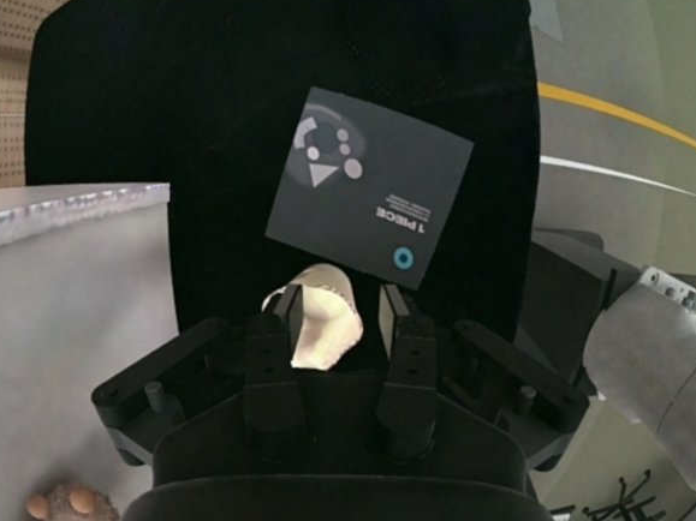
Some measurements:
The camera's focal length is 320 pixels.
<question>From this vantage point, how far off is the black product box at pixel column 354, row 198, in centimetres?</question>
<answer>18.9 centimetres</answer>
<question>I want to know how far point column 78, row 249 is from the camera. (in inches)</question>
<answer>5.8 inches</answer>
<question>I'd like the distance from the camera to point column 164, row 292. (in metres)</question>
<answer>0.249 metres</answer>
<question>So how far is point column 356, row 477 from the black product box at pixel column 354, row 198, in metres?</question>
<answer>0.173 metres</answer>
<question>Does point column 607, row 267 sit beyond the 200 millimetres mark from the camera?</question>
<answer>yes</answer>
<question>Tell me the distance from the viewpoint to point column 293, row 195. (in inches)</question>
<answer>7.6 inches</answer>
